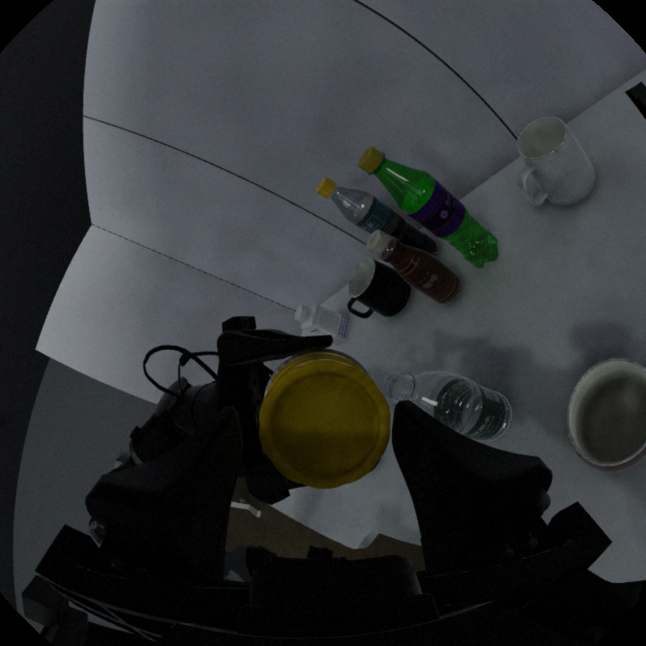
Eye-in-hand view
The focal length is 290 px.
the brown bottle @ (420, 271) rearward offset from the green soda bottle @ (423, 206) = 7.5 cm
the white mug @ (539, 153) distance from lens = 28.3 cm
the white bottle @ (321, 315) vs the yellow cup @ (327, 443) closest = the yellow cup
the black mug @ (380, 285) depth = 50.1 cm
